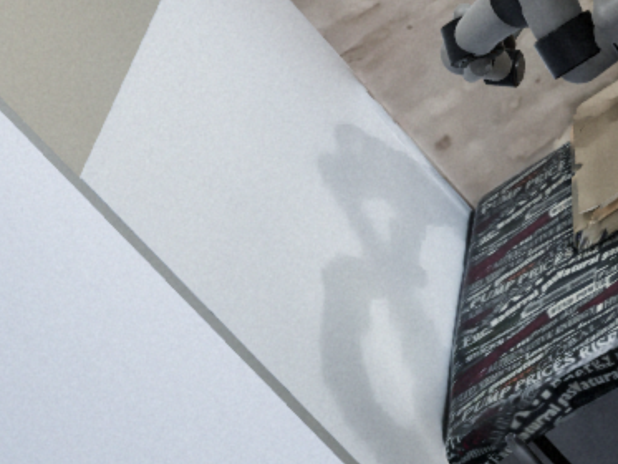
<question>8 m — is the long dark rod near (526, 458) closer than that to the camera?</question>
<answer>yep</answer>
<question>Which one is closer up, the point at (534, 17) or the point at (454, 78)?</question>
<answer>point at (534, 17)</answer>
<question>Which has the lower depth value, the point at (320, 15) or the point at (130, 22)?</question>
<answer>point at (130, 22)</answer>
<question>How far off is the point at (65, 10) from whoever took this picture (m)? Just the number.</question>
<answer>3.40</answer>
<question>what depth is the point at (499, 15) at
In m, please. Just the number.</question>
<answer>3.11</answer>
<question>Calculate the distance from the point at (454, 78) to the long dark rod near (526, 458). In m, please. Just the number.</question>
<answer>0.94</answer>
